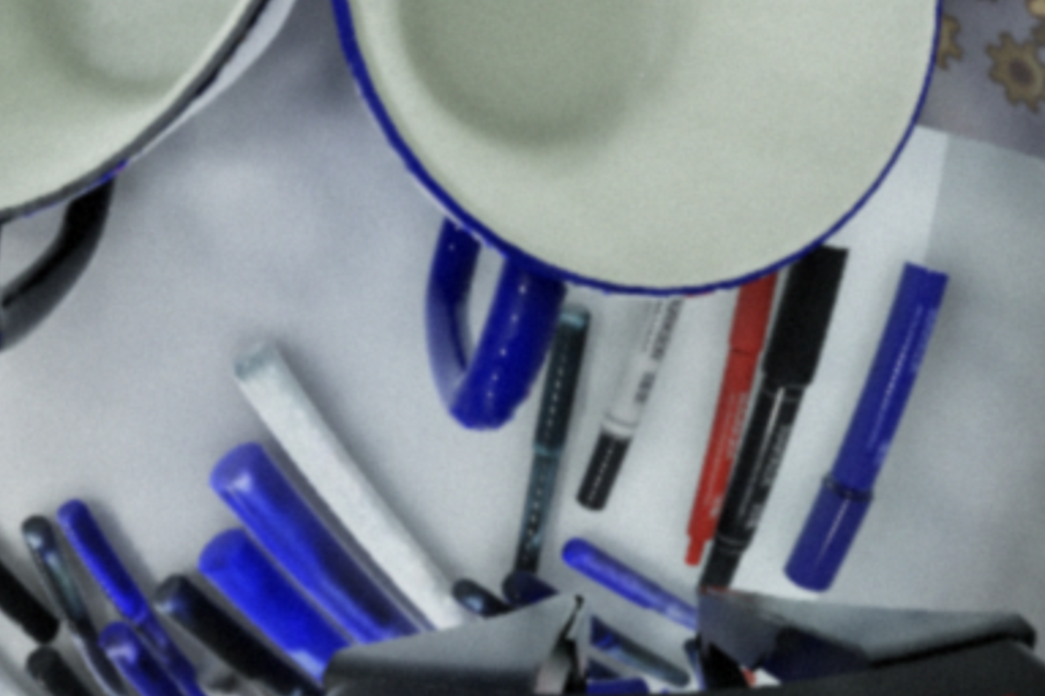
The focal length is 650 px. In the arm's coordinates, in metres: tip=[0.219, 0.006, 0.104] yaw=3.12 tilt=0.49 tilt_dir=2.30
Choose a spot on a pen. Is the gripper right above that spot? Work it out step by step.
Pen: pixel (315, 555)
Where the gripper would land: (544, 454)
Offset right in the picture ≈ -0.070 m
Offset up in the picture ≈ -0.017 m
Picture right, in the arm's axes = (cos(yaw), sin(yaw)) = (cos(3.12), sin(3.12)) = (-1.000, 0.022)
Picture up, in the arm's axes = (-sin(yaw), cos(yaw)) = (-0.022, -1.000)
Move = offset right × picture right + offset up × picture up = -0.070 × (-1.000, 0.022) + (-0.017) × (-0.022, -1.000) = (0.070, 0.015) m
Goal = tip + move = (0.219, 0.006) + (0.070, 0.015) = (0.289, 0.021) m
Distance to move = √(0.070² + 0.015²) = 0.072 m
Lined up (within 0.02 m)? 0.072 ≥ 0.02, so no
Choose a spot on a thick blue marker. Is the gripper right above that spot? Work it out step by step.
Thick blue marker: pixel (811, 569)
Where the gripper would land: (544, 454)
Offset right in the picture ≈ 0.105 m
Offset up in the picture ≈ -0.078 m
Picture right, in the arm's axes = (cos(yaw), sin(yaw)) = (cos(3.12), sin(3.12)) = (-1.000, 0.022)
Picture up, in the arm's axes = (-sin(yaw), cos(yaw)) = (-0.022, -1.000)
Move = offset right × picture right + offset up × picture up = 0.105 × (-1.000, 0.022) + (-0.078) × (-0.022, -1.000) = (-0.103, 0.080) m
Goal = tip + move = (0.219, 0.006) + (-0.103, 0.080) = (0.116, 0.086) m
Distance to move = √((-0.103)² + 0.080²) = 0.130 m
Lined up (within 0.02 m)? 0.130 ≥ 0.02, so no
